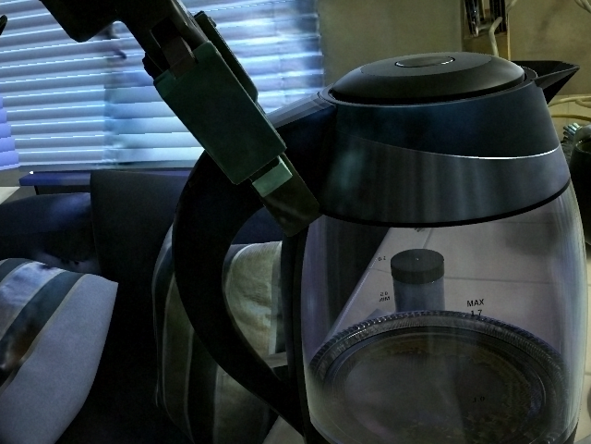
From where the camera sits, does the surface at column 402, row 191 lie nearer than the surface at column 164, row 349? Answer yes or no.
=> yes
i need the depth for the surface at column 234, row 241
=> 1434 mm
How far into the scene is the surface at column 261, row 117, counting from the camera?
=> 264 mm
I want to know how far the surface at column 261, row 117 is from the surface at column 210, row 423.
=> 955 mm
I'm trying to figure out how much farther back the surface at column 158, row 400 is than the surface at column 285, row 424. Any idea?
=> 803 mm
